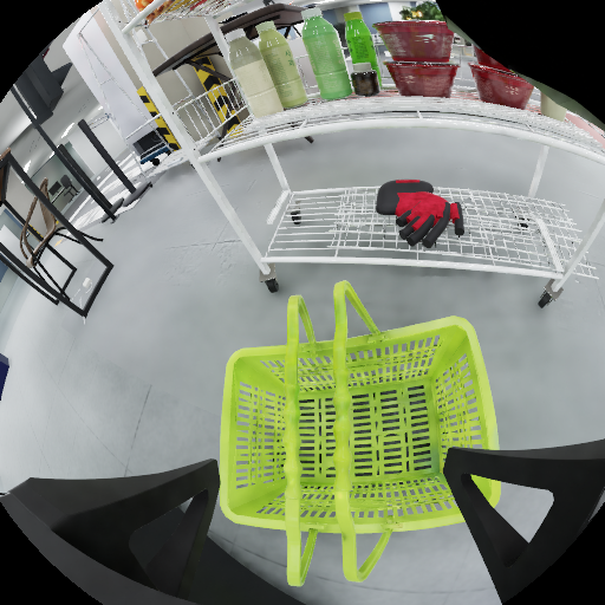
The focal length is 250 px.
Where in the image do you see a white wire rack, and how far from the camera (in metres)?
(238, 226), 0.464 metres

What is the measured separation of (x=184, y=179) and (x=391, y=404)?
165.9 centimetres

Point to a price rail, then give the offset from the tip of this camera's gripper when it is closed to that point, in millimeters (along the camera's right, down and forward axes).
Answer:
[495, 108], offset (257, -345, 113)

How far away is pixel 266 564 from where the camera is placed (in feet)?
0.97

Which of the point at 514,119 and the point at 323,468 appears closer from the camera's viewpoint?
the point at 514,119

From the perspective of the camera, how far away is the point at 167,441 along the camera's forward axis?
0.50 metres

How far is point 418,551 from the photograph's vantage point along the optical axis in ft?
0.81

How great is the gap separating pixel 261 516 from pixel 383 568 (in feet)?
0.95

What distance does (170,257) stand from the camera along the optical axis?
0.89 m

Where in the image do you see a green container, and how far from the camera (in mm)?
[330,60], 263 mm

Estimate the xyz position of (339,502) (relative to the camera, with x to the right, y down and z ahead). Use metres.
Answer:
(0.022, 0.119, 0.114)

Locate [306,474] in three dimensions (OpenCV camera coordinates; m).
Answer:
(0.008, 0.322, 0.391)

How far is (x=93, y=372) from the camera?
0.71m

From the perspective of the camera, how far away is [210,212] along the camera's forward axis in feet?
3.19

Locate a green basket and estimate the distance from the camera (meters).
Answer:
(238, 512), 0.237 meters

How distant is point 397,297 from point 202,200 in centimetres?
100.5

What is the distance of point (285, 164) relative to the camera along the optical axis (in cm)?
100.8

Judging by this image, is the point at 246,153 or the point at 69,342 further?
the point at 246,153

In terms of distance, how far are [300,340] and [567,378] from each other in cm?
62.5

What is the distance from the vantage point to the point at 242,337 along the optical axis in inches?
23.34

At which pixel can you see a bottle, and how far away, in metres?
(270,104), 0.324 metres

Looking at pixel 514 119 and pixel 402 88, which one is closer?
pixel 514 119
